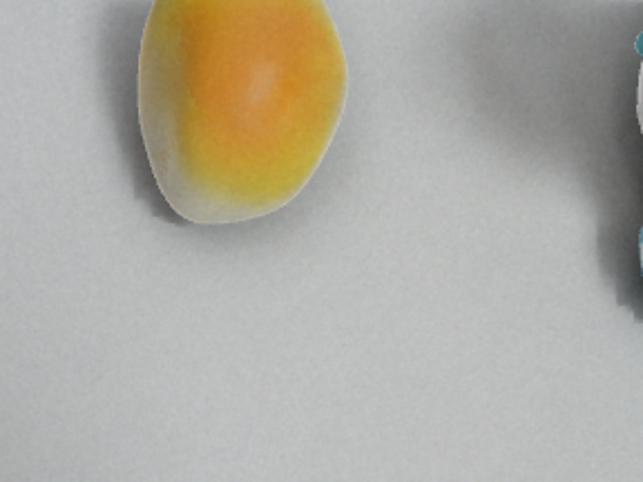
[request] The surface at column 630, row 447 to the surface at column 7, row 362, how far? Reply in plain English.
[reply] 15.1 cm
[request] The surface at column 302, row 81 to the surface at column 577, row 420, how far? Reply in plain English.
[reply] 10.3 cm
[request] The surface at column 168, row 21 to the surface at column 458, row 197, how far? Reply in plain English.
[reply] 8.6 cm
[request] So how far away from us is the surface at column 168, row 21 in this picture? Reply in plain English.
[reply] Somewhere near 37.0 cm.
